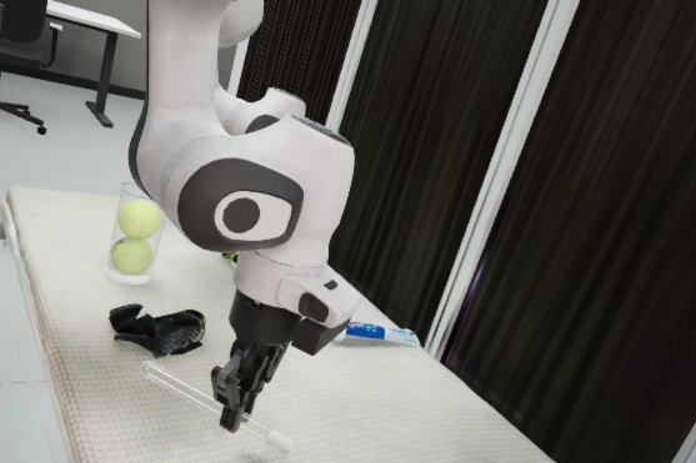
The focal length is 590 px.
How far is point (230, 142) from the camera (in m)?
0.509
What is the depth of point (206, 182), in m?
0.478
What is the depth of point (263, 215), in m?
0.505
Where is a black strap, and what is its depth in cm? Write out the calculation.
Location: (144, 330)
Endpoints: (112, 327), (202, 337)
Size in the image = √((202 - 112)² + (337 - 327)²) = 91 px
Actual size ≈ 12.1 cm
Depth = focal length · actual size / size in the image = 590 · 12.1 / 91 = 78.5 cm
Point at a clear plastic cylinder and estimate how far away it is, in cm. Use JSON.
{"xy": [125, 266], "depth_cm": 94.9}
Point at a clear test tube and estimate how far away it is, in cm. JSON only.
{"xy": [149, 371], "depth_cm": 69.3}
